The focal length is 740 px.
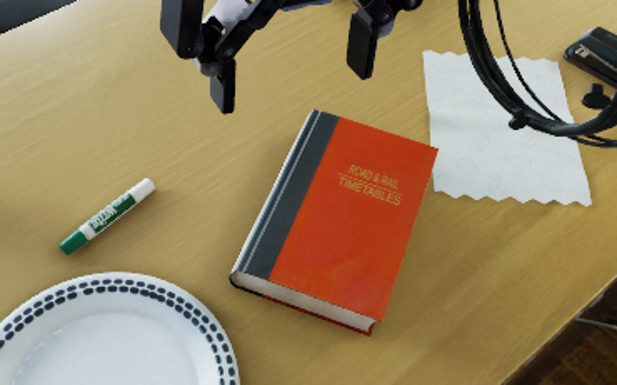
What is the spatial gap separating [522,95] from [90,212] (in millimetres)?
575

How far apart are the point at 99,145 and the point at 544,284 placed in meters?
0.549

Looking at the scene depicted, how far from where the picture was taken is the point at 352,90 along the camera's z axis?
3.208 feet

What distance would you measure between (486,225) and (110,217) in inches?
17.00

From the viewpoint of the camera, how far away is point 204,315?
76.5 cm

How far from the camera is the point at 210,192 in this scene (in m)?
0.875

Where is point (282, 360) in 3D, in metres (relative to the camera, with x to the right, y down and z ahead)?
(-0.026, 0.172, 0.763)

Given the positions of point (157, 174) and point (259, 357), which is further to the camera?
point (157, 174)

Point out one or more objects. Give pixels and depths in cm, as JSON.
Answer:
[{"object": "green marker", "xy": [122, 200], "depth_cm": 84.0}, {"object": "book", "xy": [352, 244], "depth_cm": 78.7}]

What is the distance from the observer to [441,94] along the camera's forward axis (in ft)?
3.217

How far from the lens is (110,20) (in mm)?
1028

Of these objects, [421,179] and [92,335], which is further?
[421,179]

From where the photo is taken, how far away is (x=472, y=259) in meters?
0.842

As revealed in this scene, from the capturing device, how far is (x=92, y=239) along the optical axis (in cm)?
83.1

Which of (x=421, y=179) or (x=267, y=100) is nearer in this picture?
(x=421, y=179)

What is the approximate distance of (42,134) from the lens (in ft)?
2.986

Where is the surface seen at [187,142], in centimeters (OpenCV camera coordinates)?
(-15.0, -6.2, 91.5)

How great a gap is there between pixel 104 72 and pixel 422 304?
0.511 metres
